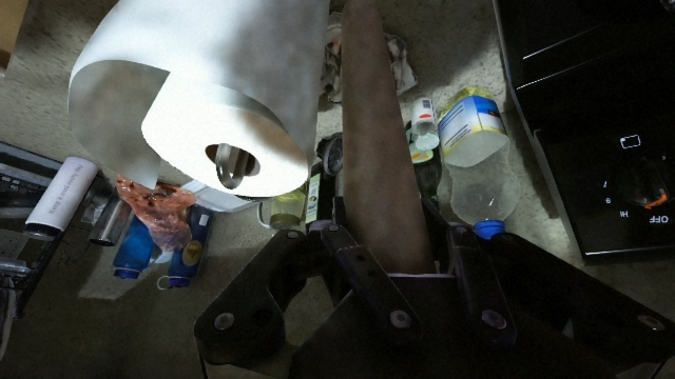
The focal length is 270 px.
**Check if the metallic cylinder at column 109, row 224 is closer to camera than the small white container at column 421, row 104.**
nope

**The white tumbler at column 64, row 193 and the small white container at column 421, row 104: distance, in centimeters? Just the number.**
90.2

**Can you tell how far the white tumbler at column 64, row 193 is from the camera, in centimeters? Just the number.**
69.2

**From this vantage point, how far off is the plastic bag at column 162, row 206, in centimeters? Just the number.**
84.4

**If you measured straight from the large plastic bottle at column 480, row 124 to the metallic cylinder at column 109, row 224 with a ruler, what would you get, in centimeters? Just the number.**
101.2

